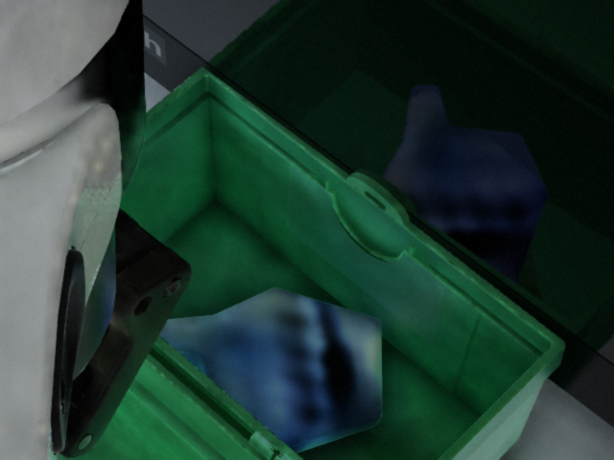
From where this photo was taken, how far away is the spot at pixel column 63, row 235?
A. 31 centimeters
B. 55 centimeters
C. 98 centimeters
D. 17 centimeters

A.

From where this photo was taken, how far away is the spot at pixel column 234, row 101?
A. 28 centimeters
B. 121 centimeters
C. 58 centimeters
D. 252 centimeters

C.

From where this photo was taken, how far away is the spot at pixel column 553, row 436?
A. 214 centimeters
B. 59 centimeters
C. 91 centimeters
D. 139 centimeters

B.

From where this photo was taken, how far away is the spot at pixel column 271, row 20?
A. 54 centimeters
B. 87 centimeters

A.

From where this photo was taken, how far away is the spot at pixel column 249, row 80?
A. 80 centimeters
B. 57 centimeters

B.

